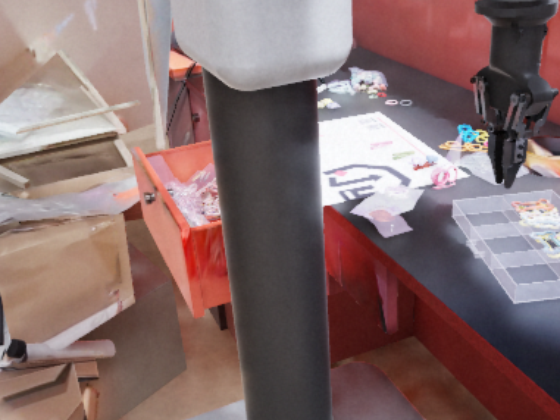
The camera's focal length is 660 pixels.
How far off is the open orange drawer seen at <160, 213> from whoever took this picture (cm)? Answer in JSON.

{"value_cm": 113.3}

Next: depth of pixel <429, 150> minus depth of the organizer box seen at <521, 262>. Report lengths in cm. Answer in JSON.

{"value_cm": 32.4}

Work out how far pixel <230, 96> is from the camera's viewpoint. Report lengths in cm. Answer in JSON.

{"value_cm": 71.0}

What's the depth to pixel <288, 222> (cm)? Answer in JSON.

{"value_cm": 77.6}

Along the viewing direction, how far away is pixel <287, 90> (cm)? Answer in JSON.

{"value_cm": 70.7}

